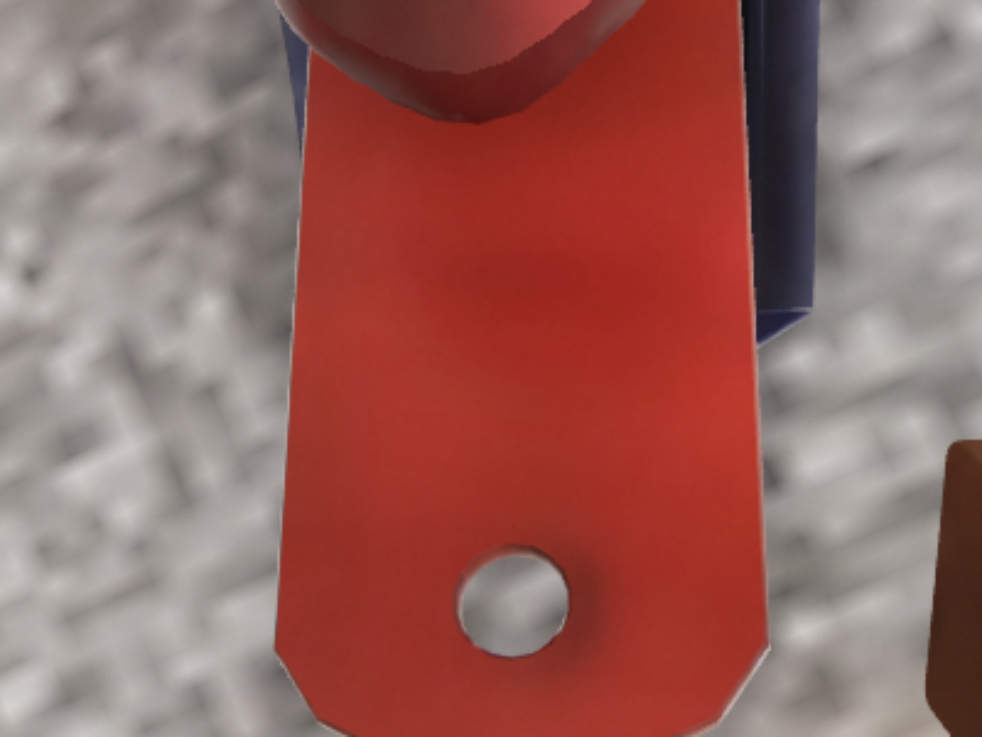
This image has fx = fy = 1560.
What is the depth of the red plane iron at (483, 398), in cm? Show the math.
Actual size ~ 3.1 cm
Opposite edges: (287, 407), (758, 386)
Size in the image = sqrt((758 - 287)**2 + (407 - 386)**2) = 471 px
Depth = focal length * actual size / size in the image = 1560 * 3.1 / 471 = 10.3 cm
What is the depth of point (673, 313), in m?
0.10
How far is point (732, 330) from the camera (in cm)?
10.0
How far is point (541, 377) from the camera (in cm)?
10.2
